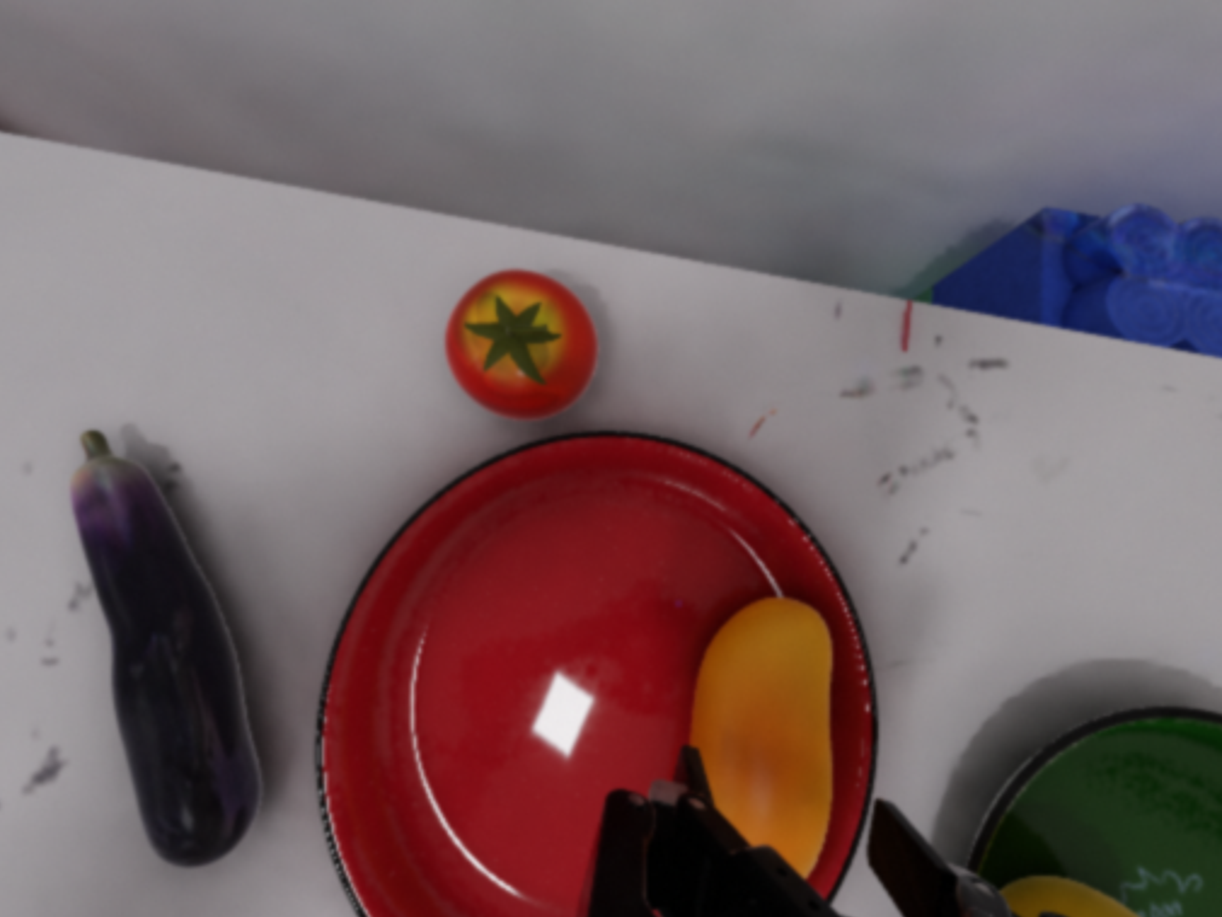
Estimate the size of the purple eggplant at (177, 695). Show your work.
Real span ≈ 18.1 cm
Endpoints: (128, 459), (213, 863)
Span in pixels = √((213 - 128)² + (863 - 459)²) = 413 px
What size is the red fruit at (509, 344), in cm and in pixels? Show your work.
Real span ≈ 7.0 cm
Endpoints: (445, 344), (597, 344)
Span in pixels = 597 - 445 = 152 px
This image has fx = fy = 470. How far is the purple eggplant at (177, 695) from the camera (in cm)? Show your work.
Depth = focal length × real span / span in pixels = 470 × 18.1 / 413 = 20.6 cm
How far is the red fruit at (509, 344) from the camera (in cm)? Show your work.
Depth = focal length × real span / span in pixels = 470 × 7.0 / 152 = 21.6 cm
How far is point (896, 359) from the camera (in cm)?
27.6
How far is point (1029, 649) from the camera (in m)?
0.25
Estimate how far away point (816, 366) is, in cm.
27.3
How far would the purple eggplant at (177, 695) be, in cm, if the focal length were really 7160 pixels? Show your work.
Depth = focal length × real span / span in pixels = 7160 × 18.1 / 413 = 313.8 cm
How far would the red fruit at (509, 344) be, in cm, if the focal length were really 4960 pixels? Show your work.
Depth = focal length × real span / span in pixels = 4960 × 7.0 / 152 = 228.4 cm
